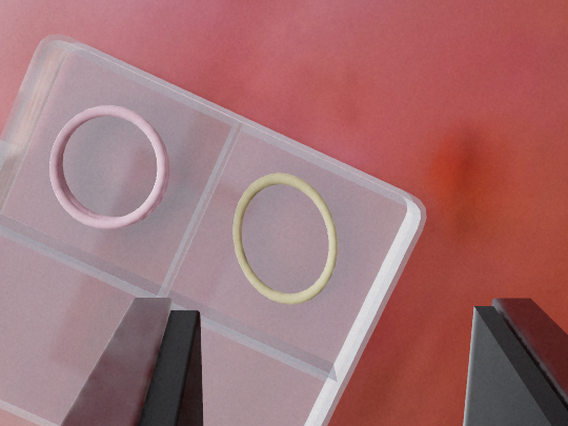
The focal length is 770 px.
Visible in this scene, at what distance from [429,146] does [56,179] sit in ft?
0.211

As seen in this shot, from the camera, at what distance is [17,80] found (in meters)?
0.134

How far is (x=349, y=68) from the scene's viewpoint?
5.27 inches

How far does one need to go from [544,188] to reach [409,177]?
0.023 m

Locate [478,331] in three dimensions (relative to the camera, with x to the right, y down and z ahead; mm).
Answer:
(20, 12, 78)

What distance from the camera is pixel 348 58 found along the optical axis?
13.4 cm

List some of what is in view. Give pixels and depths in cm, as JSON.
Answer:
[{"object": "pale yellow ring", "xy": [270, 180], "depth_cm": 13.2}, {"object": "pink ring", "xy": [110, 225], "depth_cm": 13.0}]

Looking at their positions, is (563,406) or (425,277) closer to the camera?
(563,406)

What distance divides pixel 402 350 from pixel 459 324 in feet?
0.037

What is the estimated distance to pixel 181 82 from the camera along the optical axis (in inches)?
5.29

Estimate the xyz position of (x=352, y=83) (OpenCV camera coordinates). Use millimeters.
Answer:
(12, -22, 134)

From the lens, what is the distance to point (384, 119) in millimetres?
135

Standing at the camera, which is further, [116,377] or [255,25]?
[255,25]

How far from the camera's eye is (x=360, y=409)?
14.0 cm

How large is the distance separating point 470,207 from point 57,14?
79 millimetres

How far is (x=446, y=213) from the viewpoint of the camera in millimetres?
136

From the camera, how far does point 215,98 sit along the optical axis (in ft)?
0.441
